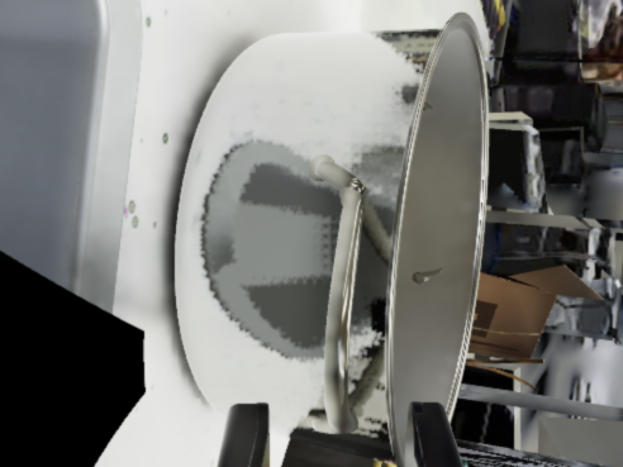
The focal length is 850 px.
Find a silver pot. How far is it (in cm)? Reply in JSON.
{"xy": [286, 272], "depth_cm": 19.3}
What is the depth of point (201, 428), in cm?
24.1
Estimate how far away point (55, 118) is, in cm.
17.5
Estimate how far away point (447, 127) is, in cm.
28.5
